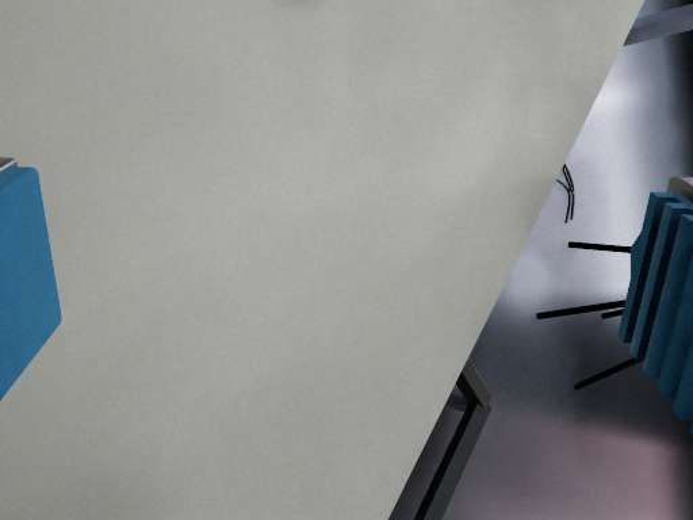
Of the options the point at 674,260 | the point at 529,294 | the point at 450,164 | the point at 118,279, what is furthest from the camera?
the point at 529,294

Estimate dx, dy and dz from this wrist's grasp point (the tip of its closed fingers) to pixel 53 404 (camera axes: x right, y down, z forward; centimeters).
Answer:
(-8.0, 4.0, 9.7)

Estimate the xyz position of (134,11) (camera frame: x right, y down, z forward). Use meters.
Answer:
(-0.064, -0.075, 0.201)

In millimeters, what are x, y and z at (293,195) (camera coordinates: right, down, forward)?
(-20, -24, 245)

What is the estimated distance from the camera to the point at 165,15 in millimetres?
209

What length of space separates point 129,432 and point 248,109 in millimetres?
113

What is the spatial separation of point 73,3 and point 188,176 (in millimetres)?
59

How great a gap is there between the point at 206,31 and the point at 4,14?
6.3cm

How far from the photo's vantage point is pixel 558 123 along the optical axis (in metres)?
0.397

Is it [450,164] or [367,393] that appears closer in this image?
[367,393]

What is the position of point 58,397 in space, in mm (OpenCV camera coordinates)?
(-79, 38, 183)

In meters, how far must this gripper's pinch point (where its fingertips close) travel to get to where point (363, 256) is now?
0.188

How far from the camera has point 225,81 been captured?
22.5 centimetres

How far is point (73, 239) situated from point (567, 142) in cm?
31.2

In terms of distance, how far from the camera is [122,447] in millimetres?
196

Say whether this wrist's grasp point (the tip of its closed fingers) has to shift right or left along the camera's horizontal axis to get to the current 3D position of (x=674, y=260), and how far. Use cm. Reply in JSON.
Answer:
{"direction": "right", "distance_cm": 3.7}

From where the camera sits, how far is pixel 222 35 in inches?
8.82

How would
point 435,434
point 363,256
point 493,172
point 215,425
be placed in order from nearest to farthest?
1. point 215,425
2. point 363,256
3. point 493,172
4. point 435,434

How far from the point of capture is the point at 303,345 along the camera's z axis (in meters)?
0.248

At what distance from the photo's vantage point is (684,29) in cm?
153.3

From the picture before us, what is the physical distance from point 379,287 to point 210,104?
0.343 feet

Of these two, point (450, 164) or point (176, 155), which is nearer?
point (176, 155)

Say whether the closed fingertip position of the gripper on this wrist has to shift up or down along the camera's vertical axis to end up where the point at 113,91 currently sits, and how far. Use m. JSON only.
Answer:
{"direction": "up", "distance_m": 0.049}

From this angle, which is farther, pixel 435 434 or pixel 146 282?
pixel 435 434

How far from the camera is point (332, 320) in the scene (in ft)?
0.849

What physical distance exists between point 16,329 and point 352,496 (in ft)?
0.698

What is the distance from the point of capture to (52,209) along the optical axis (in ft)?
0.598
